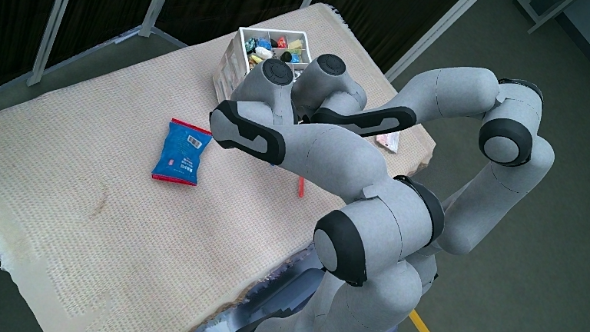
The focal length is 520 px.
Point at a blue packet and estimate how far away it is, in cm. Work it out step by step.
Location: (185, 140)
Opposite edges: (163, 148), (199, 160)
Apparent size = sqrt((199 - 163)^2 + (160 - 148)^2) = 38 px
Real size: about 10.4 cm
Distance from the camera = focal length * real size / apparent size = 520 * 10.4 / 38 = 142.3 cm
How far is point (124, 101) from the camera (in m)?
1.443
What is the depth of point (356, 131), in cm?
120.0
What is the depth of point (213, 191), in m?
1.443
